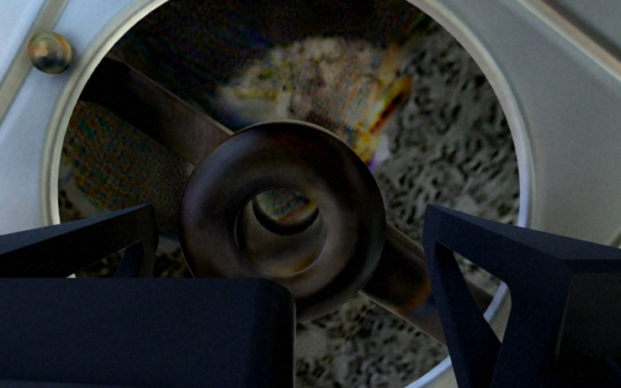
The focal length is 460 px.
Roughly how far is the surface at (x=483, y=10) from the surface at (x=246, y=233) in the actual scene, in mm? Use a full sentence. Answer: The estimated distance from the surface at (x=246, y=233) to the surface at (x=483, y=10) is 106mm.
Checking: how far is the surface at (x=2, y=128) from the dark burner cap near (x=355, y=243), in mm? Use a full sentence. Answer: A string stretched from the surface at (x=2, y=128) to the dark burner cap near (x=355, y=243) would measure 121mm.
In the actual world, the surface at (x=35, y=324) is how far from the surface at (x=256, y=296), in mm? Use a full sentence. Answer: The distance of the surface at (x=35, y=324) from the surface at (x=256, y=296) is about 32mm.
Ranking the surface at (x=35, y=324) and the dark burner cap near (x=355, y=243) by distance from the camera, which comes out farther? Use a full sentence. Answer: When the surface at (x=35, y=324) and the dark burner cap near (x=355, y=243) are compared by camera distance, the farther is the dark burner cap near (x=355, y=243).
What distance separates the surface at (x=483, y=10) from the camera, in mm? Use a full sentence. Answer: The surface at (x=483, y=10) lies at roughly 144mm from the camera.
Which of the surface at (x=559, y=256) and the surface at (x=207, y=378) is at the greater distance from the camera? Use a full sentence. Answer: Comparing the surface at (x=207, y=378) and the surface at (x=559, y=256), the more distant object is the surface at (x=559, y=256).
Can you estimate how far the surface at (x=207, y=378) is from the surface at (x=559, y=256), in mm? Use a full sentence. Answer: The real-world distance between the surface at (x=559, y=256) and the surface at (x=207, y=378) is approximately 61mm.
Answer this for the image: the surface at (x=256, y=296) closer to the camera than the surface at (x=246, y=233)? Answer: yes
